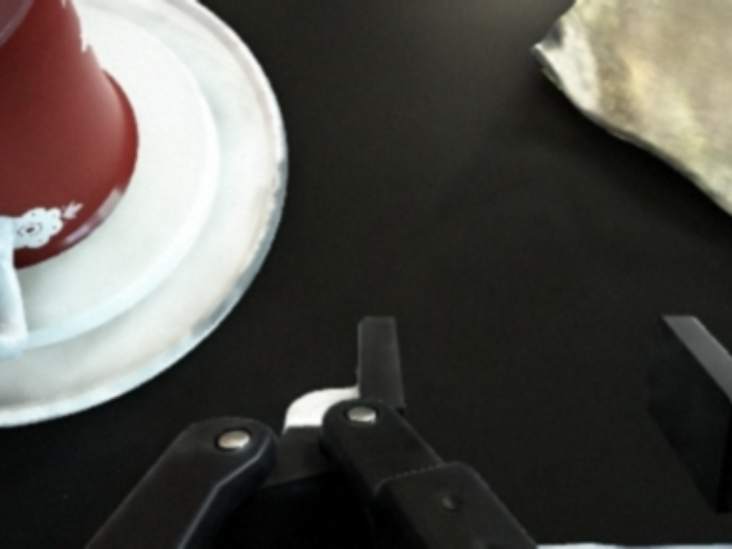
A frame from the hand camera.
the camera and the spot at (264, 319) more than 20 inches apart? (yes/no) No
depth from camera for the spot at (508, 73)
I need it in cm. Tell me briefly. The distance between the lens and the spot at (508, 73) is 33.1 centimetres.
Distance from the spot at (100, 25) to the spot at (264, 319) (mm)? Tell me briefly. distance from the spot at (264, 319) to the spot at (100, 25) is roughly 134 millimetres
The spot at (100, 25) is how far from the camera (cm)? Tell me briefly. Measured from the camera, the spot at (100, 25) is 32.1 centimetres away.
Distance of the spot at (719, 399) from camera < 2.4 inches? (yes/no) No
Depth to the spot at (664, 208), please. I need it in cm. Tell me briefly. The z-distance from the camera to the spot at (664, 208) is 30.8 centimetres.
